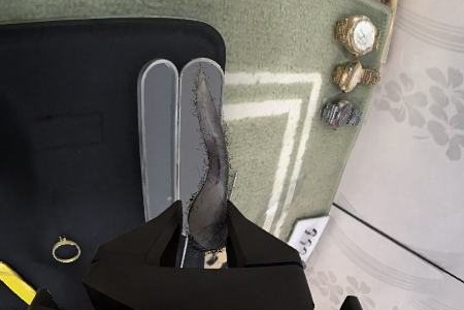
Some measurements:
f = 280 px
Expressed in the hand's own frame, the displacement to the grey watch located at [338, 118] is 14.4 cm right, 0.7 cm up and 14.1 cm forward.
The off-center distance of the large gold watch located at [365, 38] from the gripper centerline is 16.9 cm right.
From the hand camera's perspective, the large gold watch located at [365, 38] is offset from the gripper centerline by 9.6 cm up.
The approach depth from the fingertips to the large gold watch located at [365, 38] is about 14.6 cm.
